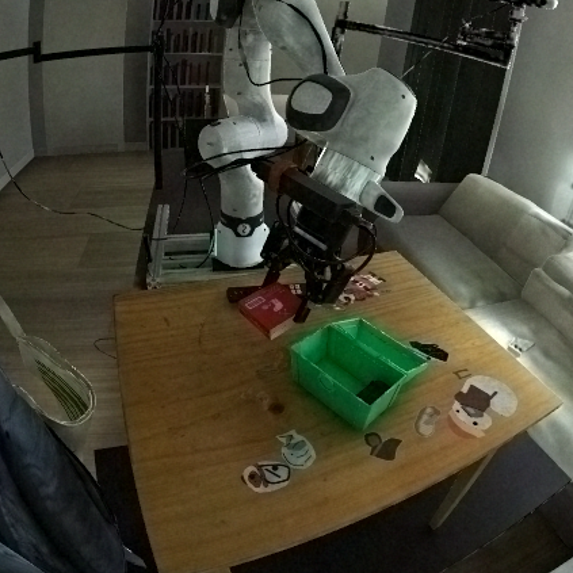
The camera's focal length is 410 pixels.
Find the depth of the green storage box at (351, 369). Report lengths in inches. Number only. 23.2
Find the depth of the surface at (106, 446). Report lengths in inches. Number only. 56.9
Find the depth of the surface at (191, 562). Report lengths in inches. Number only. 14.2
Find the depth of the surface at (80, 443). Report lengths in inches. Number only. 22.6
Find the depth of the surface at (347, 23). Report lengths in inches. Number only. 38.6
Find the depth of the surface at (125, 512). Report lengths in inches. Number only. 34.3
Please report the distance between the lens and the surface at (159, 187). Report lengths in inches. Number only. 63.4
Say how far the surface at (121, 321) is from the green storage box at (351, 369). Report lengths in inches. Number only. 15.1
